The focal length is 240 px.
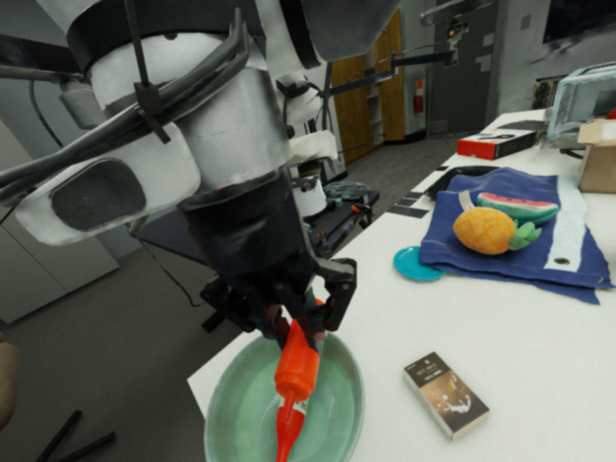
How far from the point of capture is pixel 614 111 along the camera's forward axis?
0.657 meters

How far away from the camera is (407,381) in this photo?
0.998 ft

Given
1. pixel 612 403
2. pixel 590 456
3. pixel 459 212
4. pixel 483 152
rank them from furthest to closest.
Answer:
pixel 483 152
pixel 459 212
pixel 612 403
pixel 590 456

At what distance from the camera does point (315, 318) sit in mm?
197

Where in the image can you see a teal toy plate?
(419, 271)

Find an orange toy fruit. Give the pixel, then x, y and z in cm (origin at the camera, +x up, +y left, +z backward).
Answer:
(472, 228), at (0.4, -29.5, -42.4)

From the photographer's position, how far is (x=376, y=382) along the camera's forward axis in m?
0.312

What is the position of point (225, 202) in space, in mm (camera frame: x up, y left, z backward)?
(15, 42, -122)

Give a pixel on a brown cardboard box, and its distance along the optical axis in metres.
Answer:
(605, 162), 0.500 metres

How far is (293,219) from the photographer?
152 millimetres

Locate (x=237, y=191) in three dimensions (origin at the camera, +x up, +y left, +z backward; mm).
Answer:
(21, 38, -126)

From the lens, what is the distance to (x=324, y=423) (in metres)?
0.277

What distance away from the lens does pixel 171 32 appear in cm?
8.9

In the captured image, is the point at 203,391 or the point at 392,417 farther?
the point at 203,391

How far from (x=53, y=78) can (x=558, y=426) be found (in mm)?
659

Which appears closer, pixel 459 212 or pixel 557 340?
pixel 557 340

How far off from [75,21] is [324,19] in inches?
4.82

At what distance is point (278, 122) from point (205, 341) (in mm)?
1633

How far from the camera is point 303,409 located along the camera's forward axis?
267 mm

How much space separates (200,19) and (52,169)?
7.6cm

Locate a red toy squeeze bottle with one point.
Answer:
[298,372]
